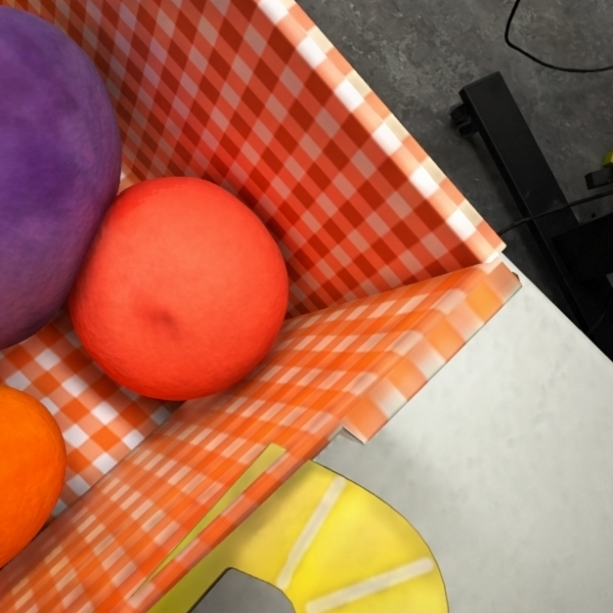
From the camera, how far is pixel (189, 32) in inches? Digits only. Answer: 6.3
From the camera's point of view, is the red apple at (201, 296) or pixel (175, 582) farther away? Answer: red apple at (201, 296)
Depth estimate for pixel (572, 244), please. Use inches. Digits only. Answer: 42.3
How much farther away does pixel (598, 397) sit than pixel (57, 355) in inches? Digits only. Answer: 1.5
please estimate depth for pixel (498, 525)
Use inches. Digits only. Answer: 9.4
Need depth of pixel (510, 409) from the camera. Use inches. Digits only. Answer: 9.6
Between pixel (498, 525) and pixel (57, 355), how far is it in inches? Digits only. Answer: 5.8
